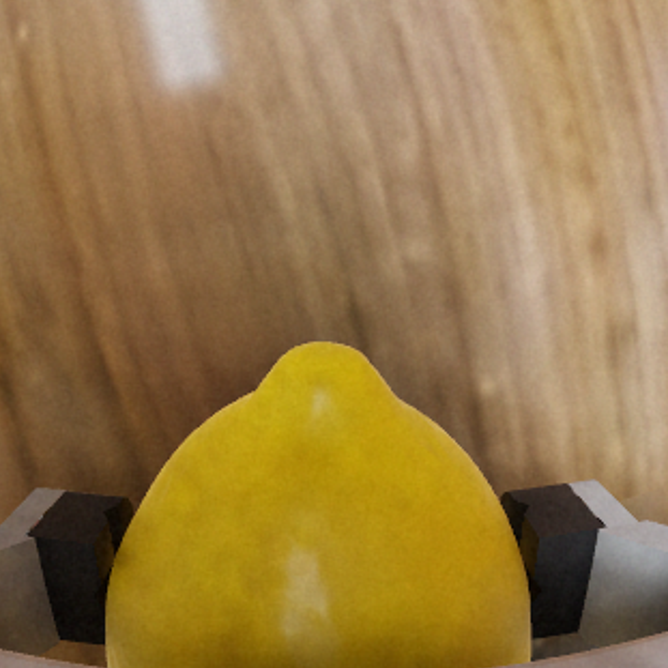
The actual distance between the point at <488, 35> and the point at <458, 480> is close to 70 mm.
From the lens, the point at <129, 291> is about 99 mm away.
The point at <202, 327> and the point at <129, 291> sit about 14 mm from each other.
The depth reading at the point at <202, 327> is 102 mm.
